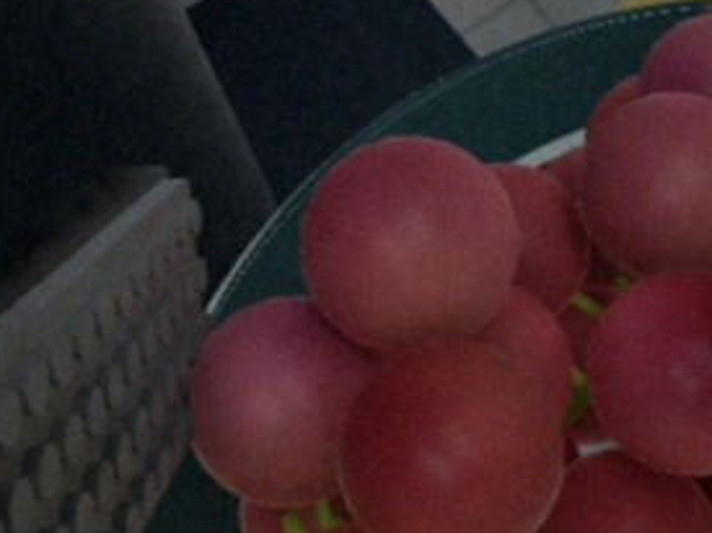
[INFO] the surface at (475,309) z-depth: 9 centimetres
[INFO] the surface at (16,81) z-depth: 22 centimetres
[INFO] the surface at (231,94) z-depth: 78 centimetres
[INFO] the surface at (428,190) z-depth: 9 centimetres
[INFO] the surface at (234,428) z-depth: 10 centimetres
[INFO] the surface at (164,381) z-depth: 9 centimetres
